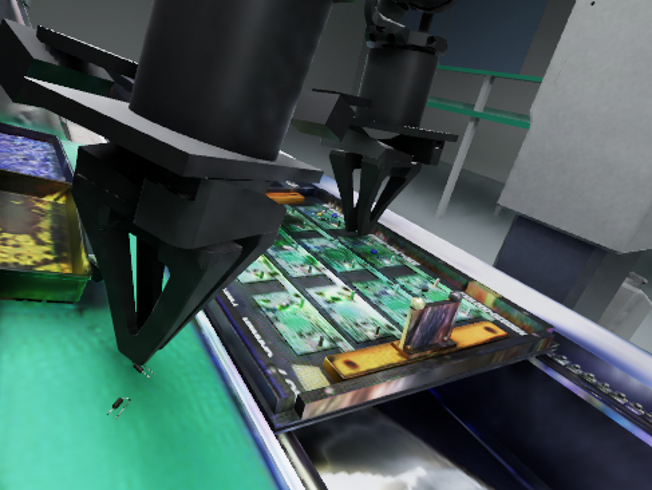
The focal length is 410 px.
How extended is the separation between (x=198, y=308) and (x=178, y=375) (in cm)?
5.0

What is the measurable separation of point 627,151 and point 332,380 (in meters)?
0.48

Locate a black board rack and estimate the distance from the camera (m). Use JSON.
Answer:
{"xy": [493, 346], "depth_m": 0.286}

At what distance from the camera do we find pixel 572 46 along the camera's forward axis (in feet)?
1.90

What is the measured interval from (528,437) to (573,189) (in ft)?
1.11

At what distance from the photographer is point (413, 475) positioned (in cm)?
32.0

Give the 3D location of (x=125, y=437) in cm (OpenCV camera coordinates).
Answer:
(-8.4, 7.9, 14.7)

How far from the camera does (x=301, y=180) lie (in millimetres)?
172

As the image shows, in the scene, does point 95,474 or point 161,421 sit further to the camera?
point 161,421

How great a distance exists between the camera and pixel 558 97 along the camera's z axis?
0.59m

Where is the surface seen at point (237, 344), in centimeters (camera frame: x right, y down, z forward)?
(-5.7, 6.0, 22.7)

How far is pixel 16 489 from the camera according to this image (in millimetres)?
110

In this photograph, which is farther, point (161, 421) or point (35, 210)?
point (35, 210)

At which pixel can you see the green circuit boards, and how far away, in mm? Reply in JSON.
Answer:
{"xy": [382, 253], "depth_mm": 412}

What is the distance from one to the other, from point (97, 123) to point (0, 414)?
0.387ft

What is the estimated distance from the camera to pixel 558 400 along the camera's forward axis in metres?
0.34

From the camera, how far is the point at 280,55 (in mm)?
128

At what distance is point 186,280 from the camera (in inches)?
5.11
